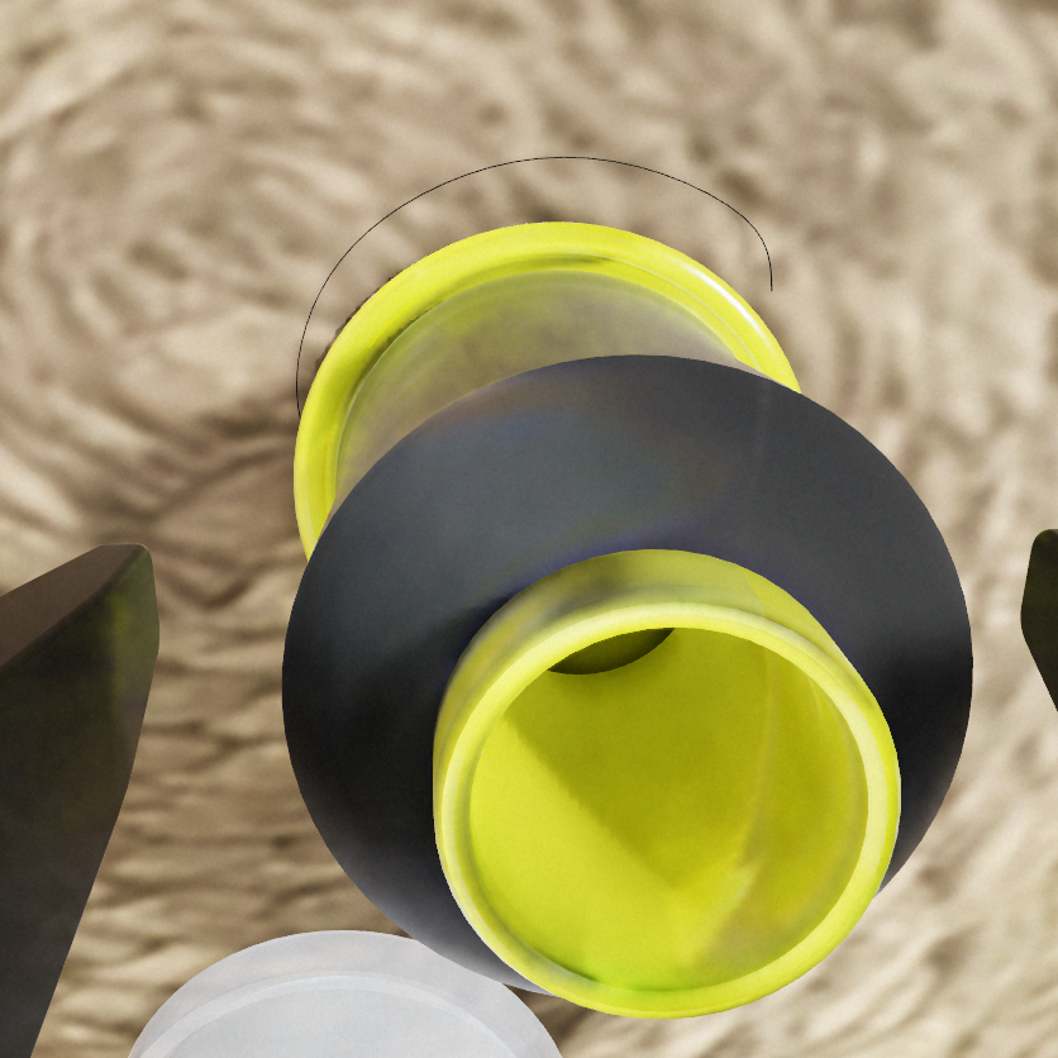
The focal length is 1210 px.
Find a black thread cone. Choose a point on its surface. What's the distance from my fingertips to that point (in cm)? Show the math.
Where the fingertips would meet: pixel (590, 592), depth ≈ 11.0 cm
Black thread cone: pixel (523, 672), depth ≈ 7.2 cm
Ahead = object depth - fingertip depth = 7.2 - 11.0 = -3.8 cm
Right of the fingertips ≈ -0.8 cm
Down from the fingertips ≈ -0.1 cm
Distance = √(ahead² + right² + down²) = √((-3.8)² + (-0.8)² + (-0.1)²) = 3.9 cm
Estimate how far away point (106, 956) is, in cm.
16.9
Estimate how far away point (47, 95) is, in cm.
14.6
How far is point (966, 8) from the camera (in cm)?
14.4
